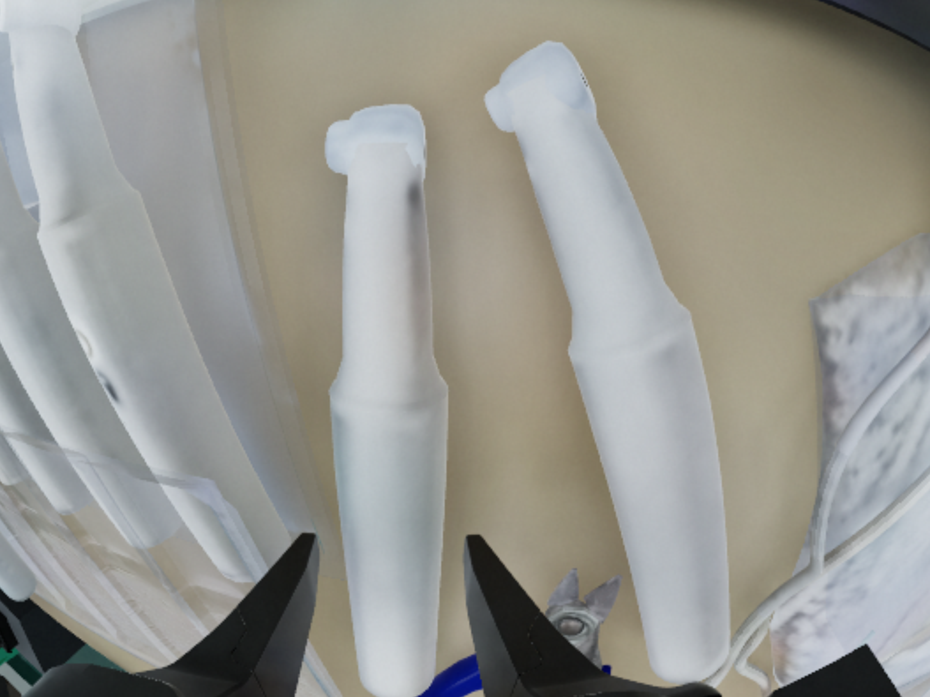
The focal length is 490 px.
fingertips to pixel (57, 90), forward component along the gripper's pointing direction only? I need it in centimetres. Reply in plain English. That'd be 1 cm.
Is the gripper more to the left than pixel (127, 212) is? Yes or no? no
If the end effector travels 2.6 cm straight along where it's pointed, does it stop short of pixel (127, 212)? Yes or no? no
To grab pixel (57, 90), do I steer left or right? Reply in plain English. Looks like left.
